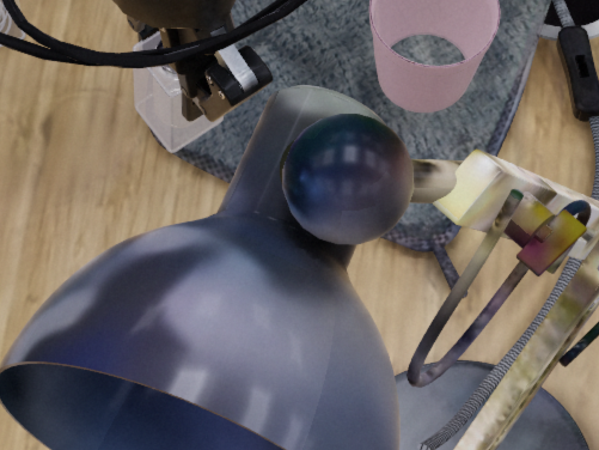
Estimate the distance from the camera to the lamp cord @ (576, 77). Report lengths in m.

Approximately 1.29 m

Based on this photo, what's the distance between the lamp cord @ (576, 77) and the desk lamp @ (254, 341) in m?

Approximately 0.62 m

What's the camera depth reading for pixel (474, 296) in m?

Approximately 1.24 m

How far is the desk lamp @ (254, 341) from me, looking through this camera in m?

Approximately 0.71 m

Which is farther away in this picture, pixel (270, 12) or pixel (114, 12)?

Pixel (114, 12)

